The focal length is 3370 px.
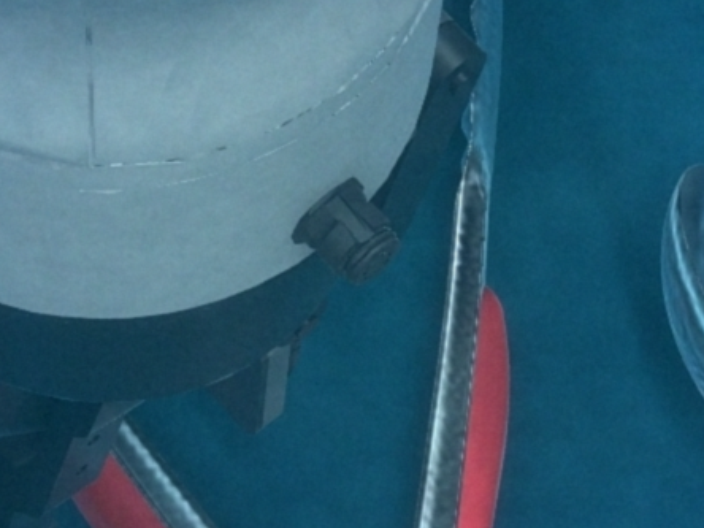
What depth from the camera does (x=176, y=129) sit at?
387mm

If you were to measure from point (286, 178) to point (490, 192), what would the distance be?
1.016 feet

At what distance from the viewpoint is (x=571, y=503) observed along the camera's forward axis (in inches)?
26.34

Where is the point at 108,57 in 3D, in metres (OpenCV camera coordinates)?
(-0.027, -0.023, 0.375)

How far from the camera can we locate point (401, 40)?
1.334ft

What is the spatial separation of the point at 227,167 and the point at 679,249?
9.99 inches

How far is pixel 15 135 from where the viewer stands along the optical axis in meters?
0.39

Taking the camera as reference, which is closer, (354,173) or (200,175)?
(200,175)

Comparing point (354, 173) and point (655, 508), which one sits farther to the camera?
point (655, 508)

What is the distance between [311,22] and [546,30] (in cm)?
36.6

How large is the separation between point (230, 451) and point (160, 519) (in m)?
0.04

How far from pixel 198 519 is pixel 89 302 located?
21.8cm

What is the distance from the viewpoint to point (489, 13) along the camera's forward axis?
70.7 cm

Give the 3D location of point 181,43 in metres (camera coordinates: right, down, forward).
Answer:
(-0.019, -0.024, 0.375)

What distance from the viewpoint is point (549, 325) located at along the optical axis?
696 mm

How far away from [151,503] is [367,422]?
0.187ft

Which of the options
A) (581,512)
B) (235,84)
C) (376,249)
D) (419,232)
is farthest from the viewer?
(419,232)

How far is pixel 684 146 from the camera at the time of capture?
72.7 centimetres

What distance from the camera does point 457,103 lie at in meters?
0.55

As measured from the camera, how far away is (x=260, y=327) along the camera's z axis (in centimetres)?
47.0

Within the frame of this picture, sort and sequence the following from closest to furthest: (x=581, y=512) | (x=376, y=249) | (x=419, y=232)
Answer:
1. (x=376, y=249)
2. (x=581, y=512)
3. (x=419, y=232)

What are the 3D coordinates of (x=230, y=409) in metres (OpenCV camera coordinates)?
(-0.022, 0.027, 0.613)
